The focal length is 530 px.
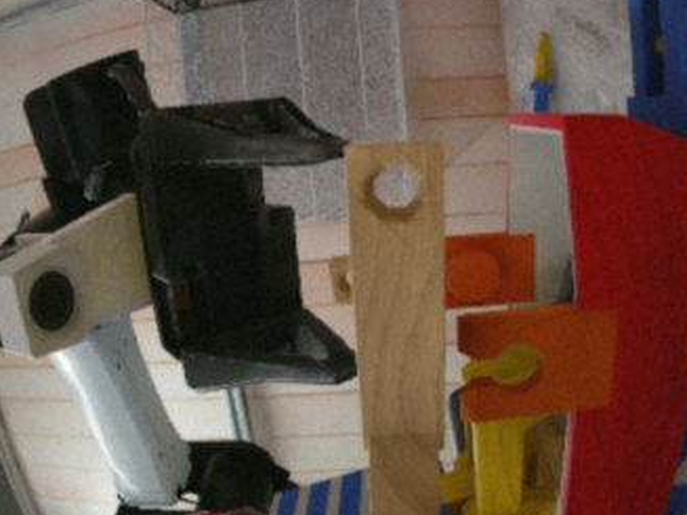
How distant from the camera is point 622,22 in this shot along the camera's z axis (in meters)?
0.272

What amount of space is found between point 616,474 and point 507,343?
0.044 m

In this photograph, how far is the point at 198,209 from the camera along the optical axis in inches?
8.46

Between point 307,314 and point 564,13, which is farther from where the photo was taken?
point 564,13

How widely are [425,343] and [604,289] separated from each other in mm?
36

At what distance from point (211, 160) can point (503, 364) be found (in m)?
0.119

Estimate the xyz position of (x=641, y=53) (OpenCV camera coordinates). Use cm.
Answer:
(7.2, -5.2, 11.0)

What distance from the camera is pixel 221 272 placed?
234 mm

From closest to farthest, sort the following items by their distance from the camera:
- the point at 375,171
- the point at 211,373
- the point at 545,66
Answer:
the point at 375,171 → the point at 211,373 → the point at 545,66

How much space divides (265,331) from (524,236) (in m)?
0.125

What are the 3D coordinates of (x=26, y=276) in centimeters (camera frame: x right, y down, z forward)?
(-10.4, 0.5, 15.2)

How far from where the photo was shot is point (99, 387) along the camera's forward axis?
1.104 ft

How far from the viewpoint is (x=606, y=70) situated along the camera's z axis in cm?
31.1

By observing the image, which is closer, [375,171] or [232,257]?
[375,171]

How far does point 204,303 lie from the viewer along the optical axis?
0.812 ft

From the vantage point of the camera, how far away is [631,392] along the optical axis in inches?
3.67

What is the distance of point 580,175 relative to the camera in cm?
8.9
